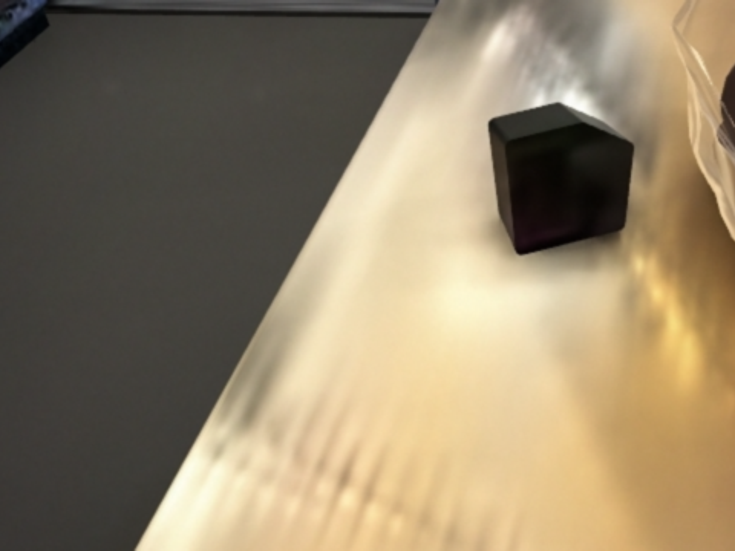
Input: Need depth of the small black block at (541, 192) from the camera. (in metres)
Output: Approximately 0.25 meters
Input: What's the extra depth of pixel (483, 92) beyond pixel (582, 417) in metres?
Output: Approximately 0.12 meters
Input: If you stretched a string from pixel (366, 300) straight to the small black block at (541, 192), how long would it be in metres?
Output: Approximately 0.06 meters
